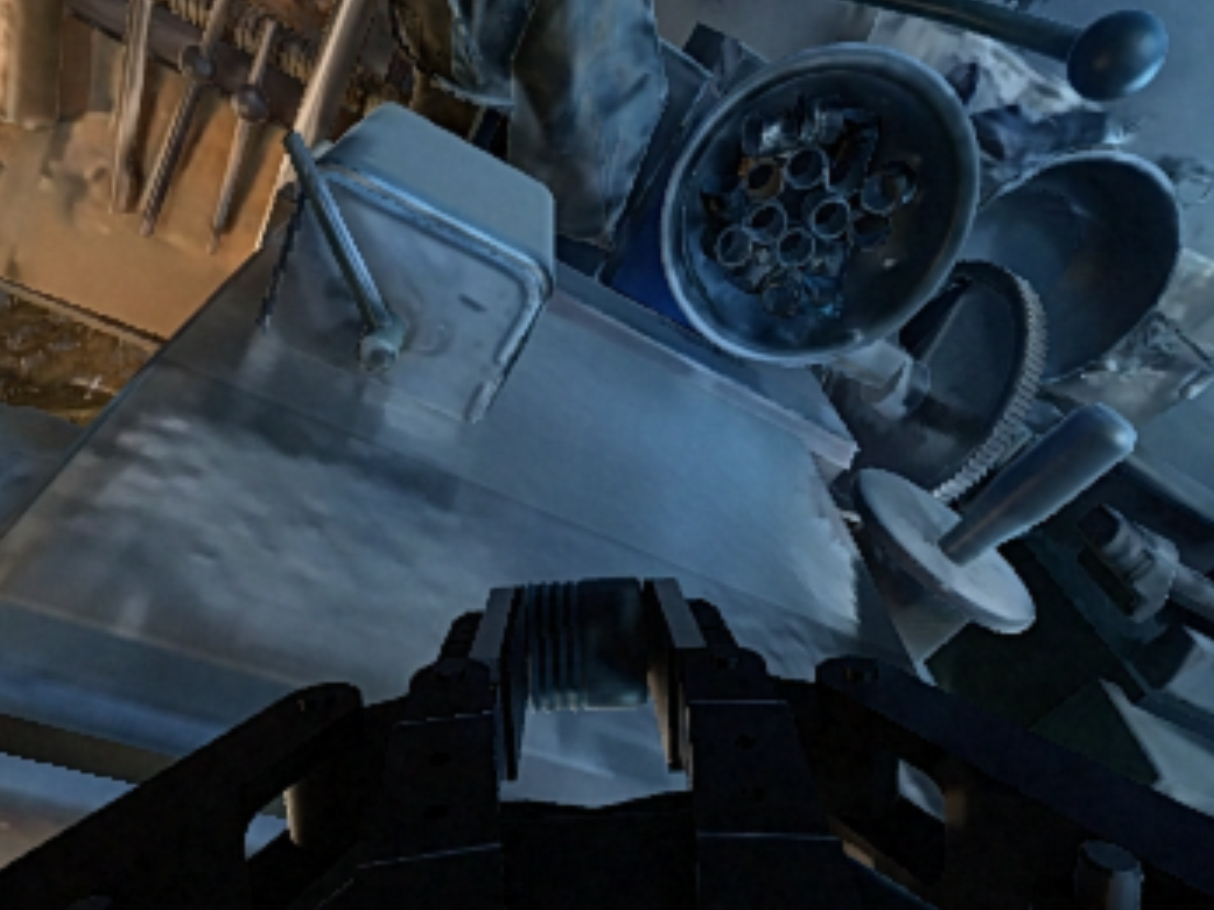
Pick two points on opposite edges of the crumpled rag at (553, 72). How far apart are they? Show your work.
Real size ≈ 13.4 cm
Opposite edges: (431, 78), (664, 67)
Size in pixels = √((664 - 431)² + (78 - 67)²) = 233 px
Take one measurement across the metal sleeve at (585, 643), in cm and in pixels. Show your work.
Real size ≈ 2.7 cm
Opposite edges: (582, 578), (590, 710)
Size in pixels = √((590 - 582)² + (710 - 578)²) = 132 px
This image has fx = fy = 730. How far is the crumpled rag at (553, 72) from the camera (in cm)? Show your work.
Distance = focal length × real size / size in pixels = 730 × 13.4 / 233 = 42.0 cm
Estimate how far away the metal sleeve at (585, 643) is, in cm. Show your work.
Distance = focal length × real size / size in pixels = 730 × 2.7 / 132 = 14.9 cm
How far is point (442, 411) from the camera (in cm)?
31.9
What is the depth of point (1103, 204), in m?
1.040
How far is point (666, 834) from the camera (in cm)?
7.5
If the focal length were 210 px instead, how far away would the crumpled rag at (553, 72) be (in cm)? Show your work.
Distance = focal length × real size / size in pixels = 210 × 13.4 / 233 = 12.1 cm
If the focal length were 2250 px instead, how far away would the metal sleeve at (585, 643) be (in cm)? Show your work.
Distance = focal length × real size / size in pixels = 2250 × 2.7 / 132 = 46.0 cm
